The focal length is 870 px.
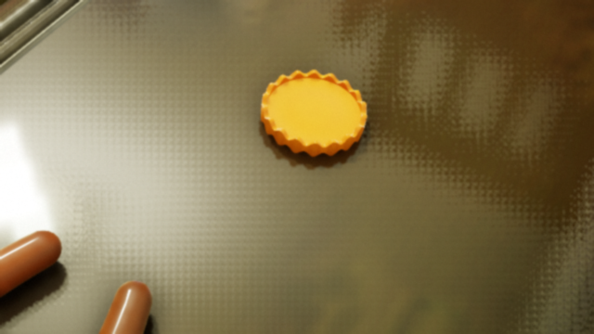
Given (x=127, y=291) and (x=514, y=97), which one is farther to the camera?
(x=514, y=97)

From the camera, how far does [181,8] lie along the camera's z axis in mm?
293

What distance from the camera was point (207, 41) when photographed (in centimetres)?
28.3

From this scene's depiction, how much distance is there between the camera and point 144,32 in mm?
283

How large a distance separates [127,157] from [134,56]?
0.043 metres

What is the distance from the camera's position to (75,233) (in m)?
0.226

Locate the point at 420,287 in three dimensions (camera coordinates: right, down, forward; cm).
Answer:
(3.3, 3.2, 22.7)

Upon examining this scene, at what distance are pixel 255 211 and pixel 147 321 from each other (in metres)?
0.045

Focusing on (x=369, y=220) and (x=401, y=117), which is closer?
(x=369, y=220)

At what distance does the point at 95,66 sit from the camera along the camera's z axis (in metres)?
0.269

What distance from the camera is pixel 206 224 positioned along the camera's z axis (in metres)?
0.233

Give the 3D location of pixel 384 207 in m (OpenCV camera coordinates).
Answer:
(0.025, 0.011, 0.244)

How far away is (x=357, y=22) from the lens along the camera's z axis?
0.981 ft

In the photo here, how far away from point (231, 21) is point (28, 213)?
0.100m

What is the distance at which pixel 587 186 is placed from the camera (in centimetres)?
25.9

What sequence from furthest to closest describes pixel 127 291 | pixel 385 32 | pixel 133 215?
pixel 385 32 → pixel 133 215 → pixel 127 291

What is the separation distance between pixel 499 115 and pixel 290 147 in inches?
2.79
